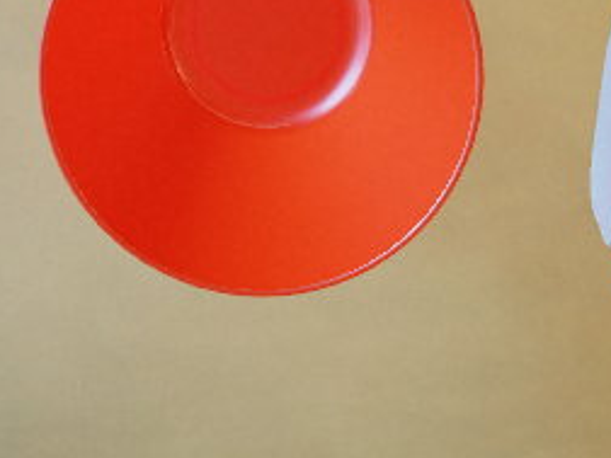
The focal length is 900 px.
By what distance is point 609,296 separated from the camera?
270mm

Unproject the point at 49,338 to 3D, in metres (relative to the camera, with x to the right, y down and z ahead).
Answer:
(-0.077, 0.033, 0.269)

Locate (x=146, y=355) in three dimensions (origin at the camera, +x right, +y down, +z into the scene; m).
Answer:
(-0.048, 0.038, 0.272)

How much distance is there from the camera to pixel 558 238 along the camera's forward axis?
263 mm

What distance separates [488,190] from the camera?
0.842 ft

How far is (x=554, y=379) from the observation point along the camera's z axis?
10.98 inches

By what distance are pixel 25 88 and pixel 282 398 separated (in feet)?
0.390

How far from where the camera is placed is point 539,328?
273 millimetres

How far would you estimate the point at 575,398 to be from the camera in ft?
0.924

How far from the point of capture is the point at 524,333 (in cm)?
27.3

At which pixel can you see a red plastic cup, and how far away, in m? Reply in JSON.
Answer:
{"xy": [333, 27], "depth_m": 0.238}

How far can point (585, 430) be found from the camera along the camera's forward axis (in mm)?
286
